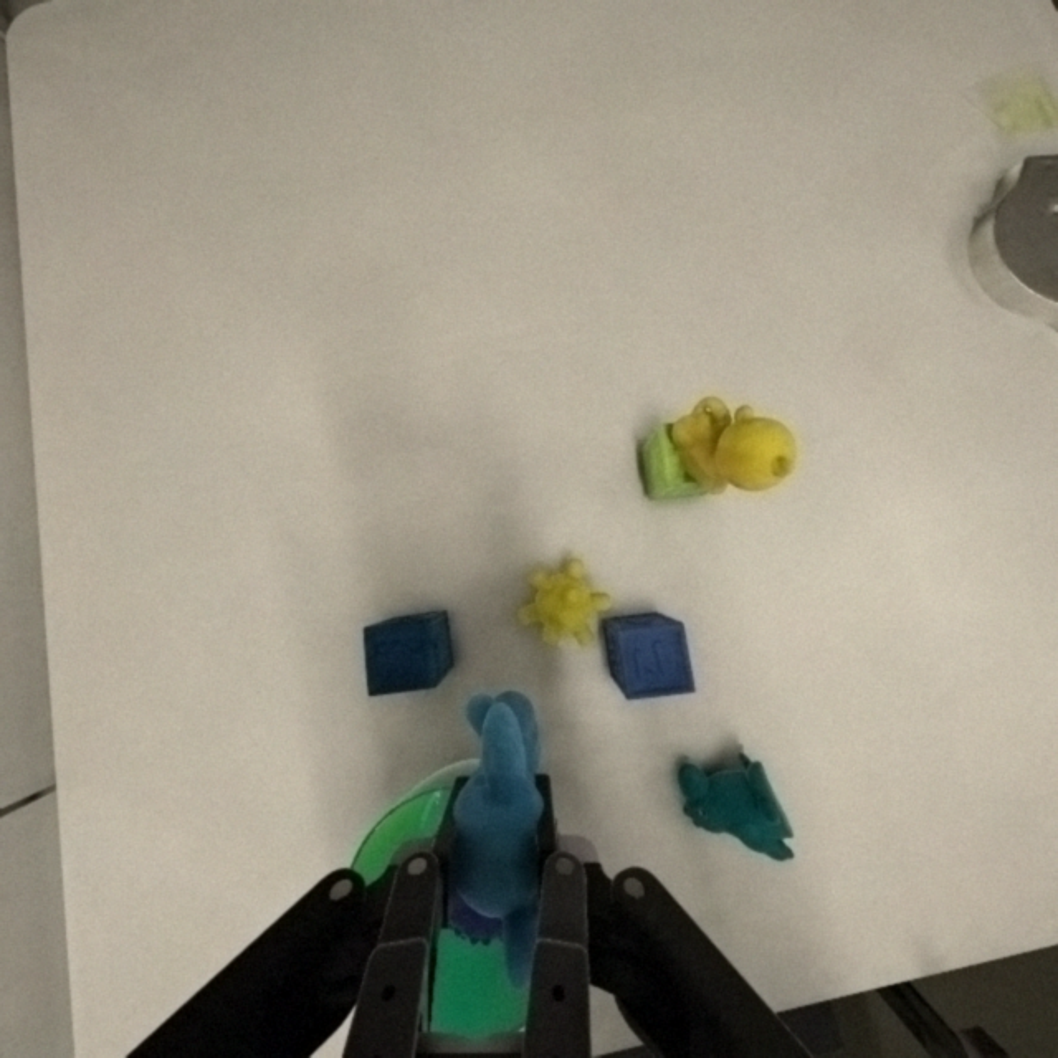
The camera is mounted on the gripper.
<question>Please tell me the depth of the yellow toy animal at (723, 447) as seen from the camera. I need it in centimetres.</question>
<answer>20.8 cm</answer>
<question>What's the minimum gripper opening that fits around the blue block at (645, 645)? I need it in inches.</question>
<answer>2.6 in</answer>
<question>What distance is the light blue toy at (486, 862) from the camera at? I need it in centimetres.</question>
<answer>10.0 cm</answer>
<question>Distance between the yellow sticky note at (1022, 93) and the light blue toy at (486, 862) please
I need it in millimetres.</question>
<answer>844 mm</answer>
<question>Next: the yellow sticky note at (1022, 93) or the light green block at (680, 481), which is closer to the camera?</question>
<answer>The light green block</answer>
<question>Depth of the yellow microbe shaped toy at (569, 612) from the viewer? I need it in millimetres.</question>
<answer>253 mm</answer>
